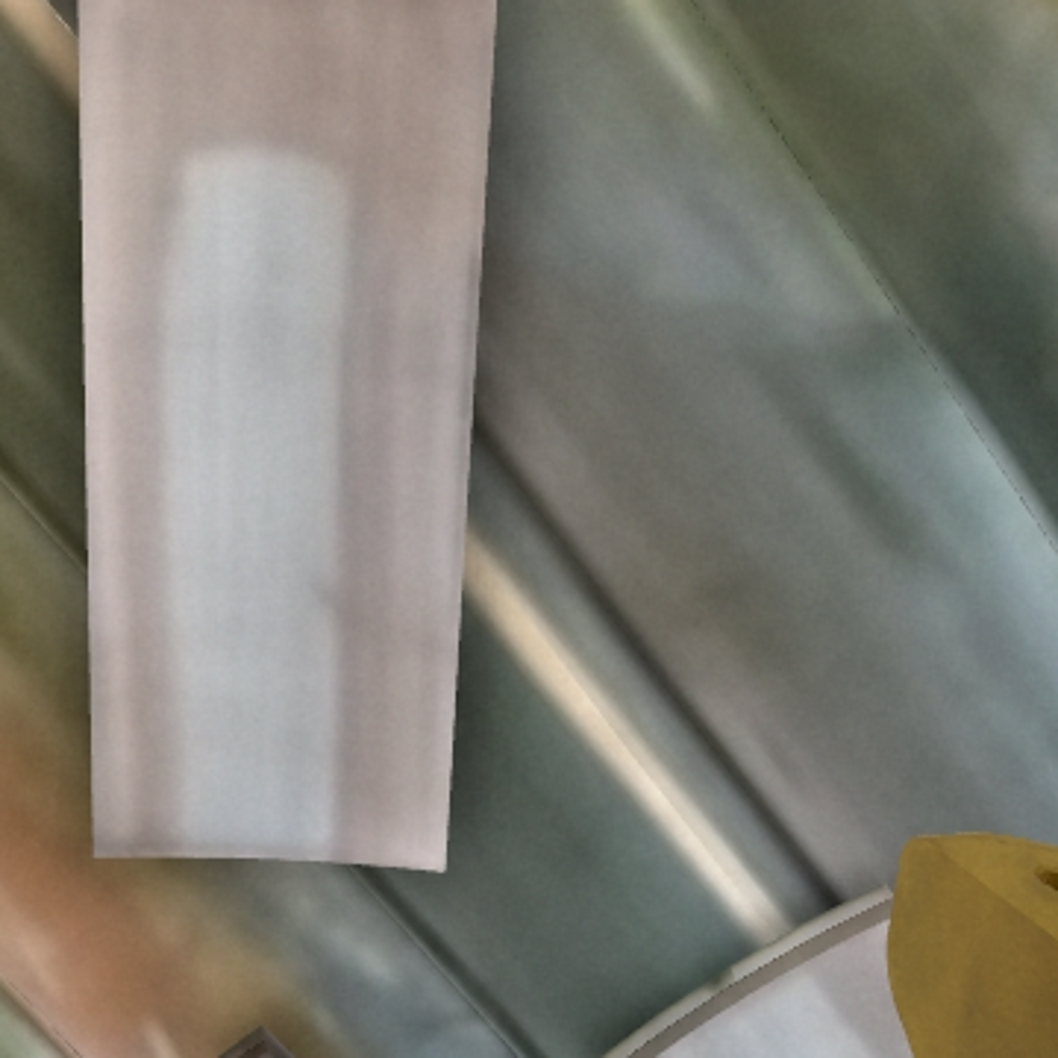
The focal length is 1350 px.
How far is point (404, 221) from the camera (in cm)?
14.7
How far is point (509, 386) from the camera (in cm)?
16.0
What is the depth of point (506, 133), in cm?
15.2
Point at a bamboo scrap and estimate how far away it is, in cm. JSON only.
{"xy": [310, 198], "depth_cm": 14.7}
